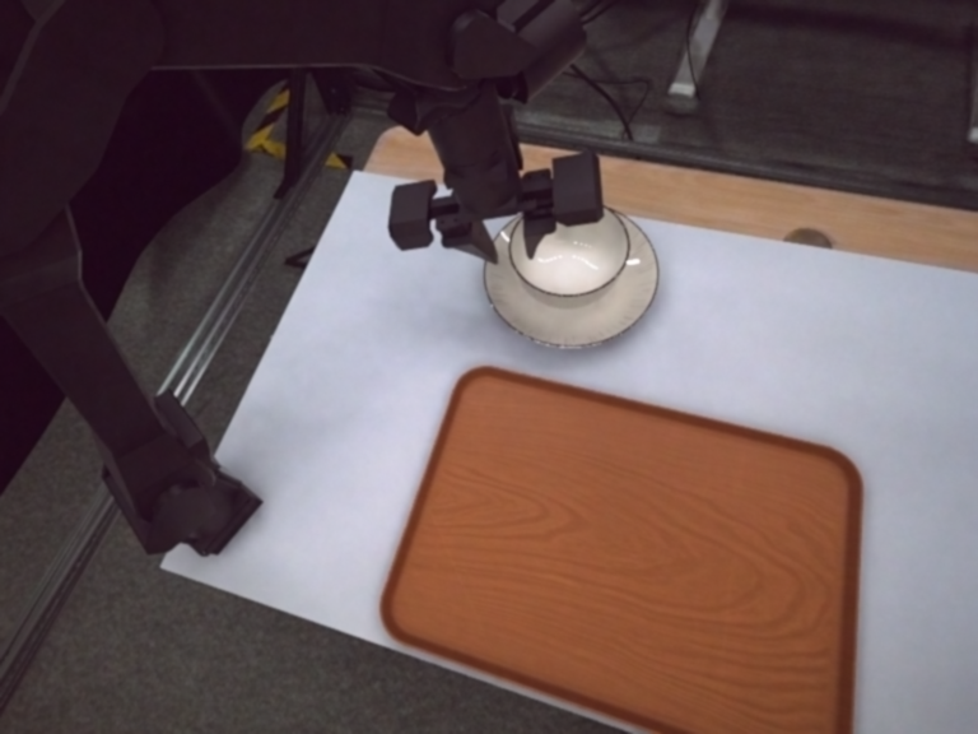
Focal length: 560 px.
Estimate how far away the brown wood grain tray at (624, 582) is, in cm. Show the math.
Physical size ≈ 38.2 cm
Edge pixels: (410, 511), (858, 617)
Apparent size = √((858 - 410)² + (617 - 511)²) = 460 px
Distance = focal length × physical size / apparent size = 560 × 38.2 / 460 = 46.5 cm
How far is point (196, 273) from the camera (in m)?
1.471
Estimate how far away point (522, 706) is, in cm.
100.7
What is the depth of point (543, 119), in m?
1.592
